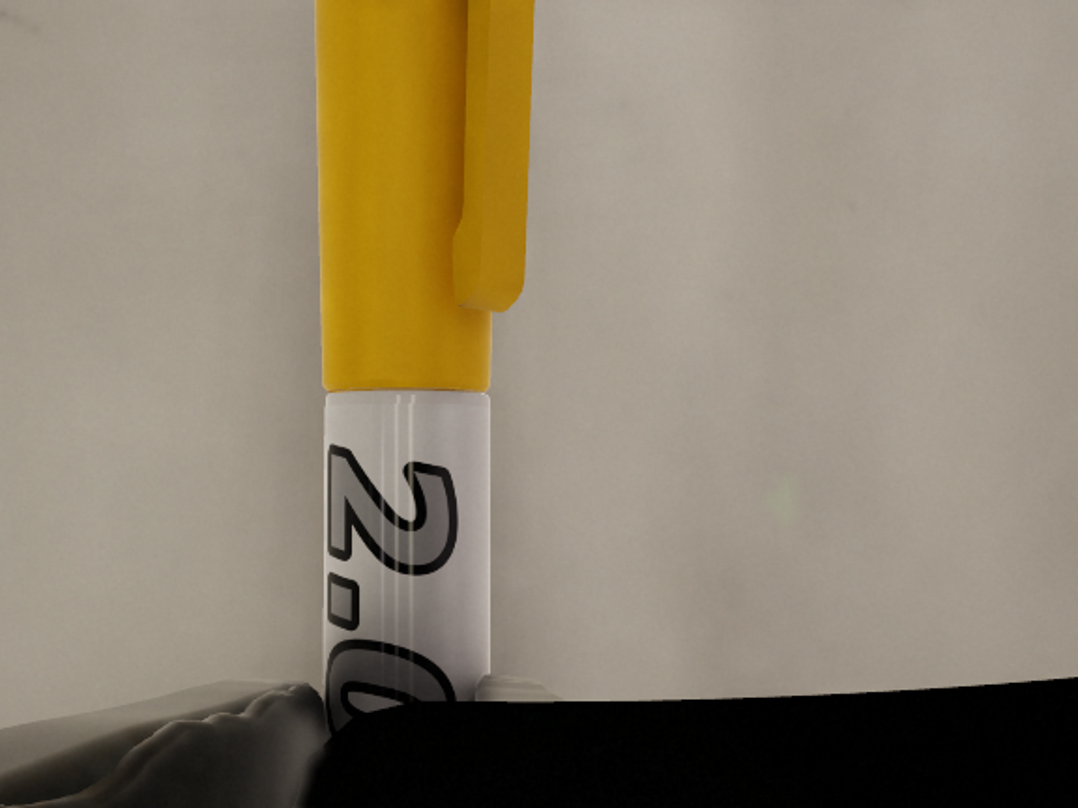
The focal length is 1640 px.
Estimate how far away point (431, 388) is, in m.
0.10
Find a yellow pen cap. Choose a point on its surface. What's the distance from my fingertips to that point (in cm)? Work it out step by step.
Where the fingertips would meet: at (398, 647), depth ≈ 9.8 cm
Yellow pen cap: at (453, 72), depth ≈ 9.9 cm
Ahead = object depth - fingertip depth = 9.9 - 9.8 = 0.1 cm
Right of the fingertips ≈ 0.3 cm
Down from the fingertips ≈ -3.5 cm
Straight-line distance = √(ahead² + right² + down²) = √(0.1² + 0.3² + (-3.5)²) = 3.5 cm
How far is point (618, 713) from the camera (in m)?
0.02
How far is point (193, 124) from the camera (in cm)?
16.1
